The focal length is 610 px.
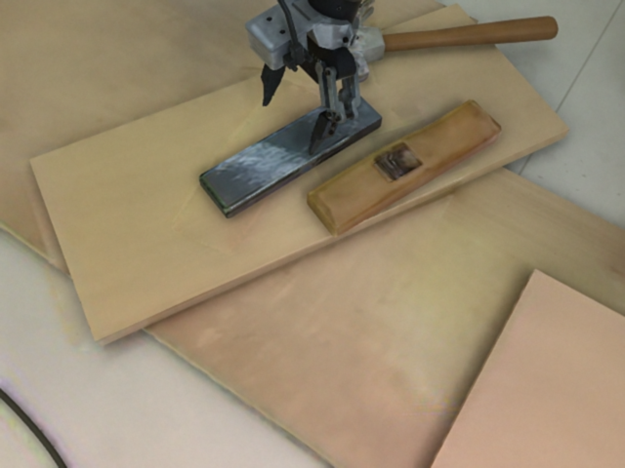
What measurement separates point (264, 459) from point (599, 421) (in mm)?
318

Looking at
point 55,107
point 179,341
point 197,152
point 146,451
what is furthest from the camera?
point 55,107

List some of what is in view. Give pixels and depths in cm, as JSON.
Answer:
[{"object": "cable", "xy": [47, 446], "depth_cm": 58.2}, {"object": "wooden hand plane", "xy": [395, 165], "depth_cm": 69.0}]

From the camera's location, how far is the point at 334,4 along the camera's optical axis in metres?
0.547

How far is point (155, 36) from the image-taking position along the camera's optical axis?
2.744 feet

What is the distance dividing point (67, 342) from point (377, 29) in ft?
1.724

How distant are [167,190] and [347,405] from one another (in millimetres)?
308

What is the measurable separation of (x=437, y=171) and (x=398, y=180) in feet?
0.168

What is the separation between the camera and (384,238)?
2.266 feet

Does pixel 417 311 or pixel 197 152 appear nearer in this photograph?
pixel 417 311

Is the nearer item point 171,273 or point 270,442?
point 270,442

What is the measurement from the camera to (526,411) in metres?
0.581

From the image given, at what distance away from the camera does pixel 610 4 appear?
901 mm

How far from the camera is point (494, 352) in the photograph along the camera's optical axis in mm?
609

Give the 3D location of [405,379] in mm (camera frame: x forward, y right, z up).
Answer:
(613, 93, -146)

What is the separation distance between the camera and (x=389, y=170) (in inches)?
26.94

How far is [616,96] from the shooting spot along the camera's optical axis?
0.815 m

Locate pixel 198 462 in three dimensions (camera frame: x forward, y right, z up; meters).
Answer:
(0.583, -0.108, -0.218)
